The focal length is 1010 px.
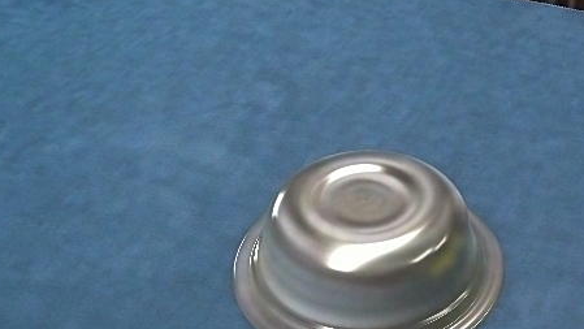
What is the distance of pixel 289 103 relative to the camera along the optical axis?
0.639 m

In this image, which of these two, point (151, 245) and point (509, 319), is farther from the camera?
point (151, 245)

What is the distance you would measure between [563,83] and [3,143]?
349 mm

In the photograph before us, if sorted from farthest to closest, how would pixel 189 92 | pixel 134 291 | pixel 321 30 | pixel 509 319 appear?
1. pixel 321 30
2. pixel 189 92
3. pixel 134 291
4. pixel 509 319

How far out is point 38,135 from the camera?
0.629 meters

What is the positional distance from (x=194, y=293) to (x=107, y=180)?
112 millimetres

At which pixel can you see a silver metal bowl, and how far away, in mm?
[340, 298], 463 mm

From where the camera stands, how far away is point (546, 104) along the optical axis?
0.618 m

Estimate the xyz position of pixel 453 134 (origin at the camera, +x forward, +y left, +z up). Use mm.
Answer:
(600, -96, 18)

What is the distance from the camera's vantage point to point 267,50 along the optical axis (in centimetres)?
69.2

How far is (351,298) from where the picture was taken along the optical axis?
46.2cm

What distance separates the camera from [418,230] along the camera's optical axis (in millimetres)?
469

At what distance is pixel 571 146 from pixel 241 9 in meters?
0.274

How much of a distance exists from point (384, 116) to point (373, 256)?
0.581 feet

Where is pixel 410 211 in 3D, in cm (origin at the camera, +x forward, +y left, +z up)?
(48.1, -5.6, -2.2)

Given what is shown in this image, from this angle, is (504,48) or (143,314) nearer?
(143,314)

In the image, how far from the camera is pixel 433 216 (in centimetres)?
47.6

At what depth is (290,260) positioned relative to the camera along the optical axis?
473 mm
